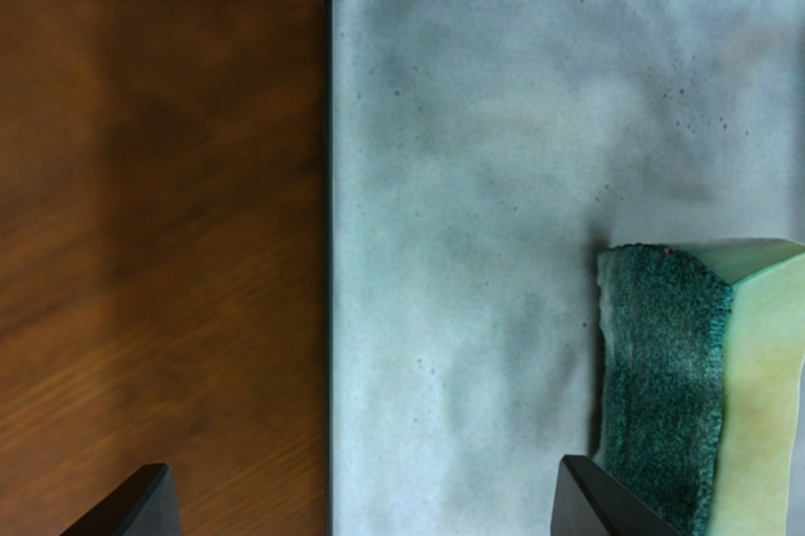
Query: Looking at the image, does the spot at pixel 752,245 sit to the right of the end effector? Format: JSON
Result: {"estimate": true}
Query: How far back from the lens is the spot at pixel 752,245? I need it in inches. No need to be exact. Format: JSON
Result: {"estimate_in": 7}
Query: Given the gripper's current pointing direction, how far ahead of the fingertips is the spot at pixel 754,295? I need it in inches. No need to be exact. Format: JSON
Result: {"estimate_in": 3}
Query: Determine whether the gripper is lined up with the spot at pixel 169,460 to a tolerance of 2 in. Format: JSON
Result: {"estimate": false}
Query: Relative to the gripper, how far over to the left or right is the spot at pixel 754,295? I need it in inches. No need to be exact. Format: JSON Positive means right.
Result: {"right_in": 3}
